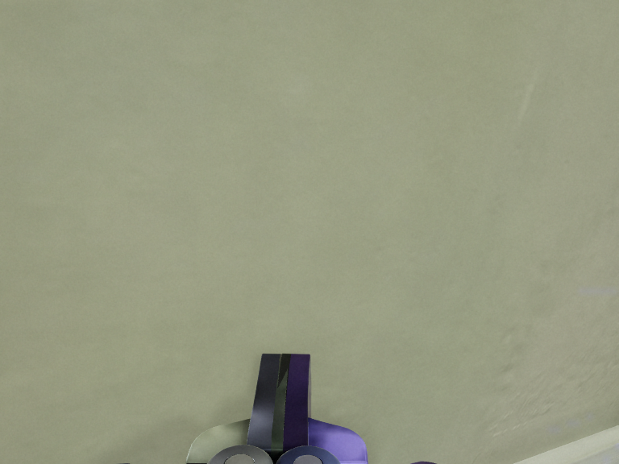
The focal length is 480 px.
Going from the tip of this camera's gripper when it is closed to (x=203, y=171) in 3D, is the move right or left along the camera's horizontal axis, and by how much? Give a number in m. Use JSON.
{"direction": "left", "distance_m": 0.025}

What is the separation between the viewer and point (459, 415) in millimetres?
271

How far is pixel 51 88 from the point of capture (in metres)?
0.112

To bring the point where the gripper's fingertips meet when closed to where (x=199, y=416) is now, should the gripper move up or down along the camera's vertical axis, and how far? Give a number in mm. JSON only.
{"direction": "down", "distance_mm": 24}

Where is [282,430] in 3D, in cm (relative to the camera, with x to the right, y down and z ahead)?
(-0.5, 4.0, 9.5)

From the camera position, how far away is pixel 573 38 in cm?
21.3

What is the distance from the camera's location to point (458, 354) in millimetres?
248

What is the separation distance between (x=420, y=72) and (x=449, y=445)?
0.213 meters

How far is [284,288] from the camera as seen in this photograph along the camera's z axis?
0.560 feet

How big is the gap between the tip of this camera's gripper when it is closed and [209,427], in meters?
0.061

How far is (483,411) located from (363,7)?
0.239 m

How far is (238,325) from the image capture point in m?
0.165

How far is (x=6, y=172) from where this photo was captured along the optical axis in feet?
0.371

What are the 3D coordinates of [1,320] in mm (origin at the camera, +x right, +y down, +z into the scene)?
(-80, 23, 123)

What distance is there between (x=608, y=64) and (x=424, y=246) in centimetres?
13.7

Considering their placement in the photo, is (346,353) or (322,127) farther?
(346,353)

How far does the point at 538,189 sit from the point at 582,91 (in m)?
0.051

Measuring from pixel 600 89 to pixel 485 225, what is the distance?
94mm

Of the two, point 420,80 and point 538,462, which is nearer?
point 420,80

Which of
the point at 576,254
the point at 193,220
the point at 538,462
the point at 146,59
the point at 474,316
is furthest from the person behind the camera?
the point at 538,462

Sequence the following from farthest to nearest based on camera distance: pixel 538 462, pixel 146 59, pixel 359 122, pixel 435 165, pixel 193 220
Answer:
pixel 538 462 > pixel 435 165 > pixel 359 122 > pixel 193 220 > pixel 146 59

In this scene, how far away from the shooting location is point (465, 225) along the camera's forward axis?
216mm

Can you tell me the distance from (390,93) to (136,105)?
8.7 cm

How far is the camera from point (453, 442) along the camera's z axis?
27.7 centimetres

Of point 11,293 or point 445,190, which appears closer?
point 11,293

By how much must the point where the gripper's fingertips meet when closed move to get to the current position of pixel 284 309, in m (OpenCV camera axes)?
(-0.003, -0.013, 0.045)

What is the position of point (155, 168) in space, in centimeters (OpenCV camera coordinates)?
(-4.3, -1.8, 13.2)
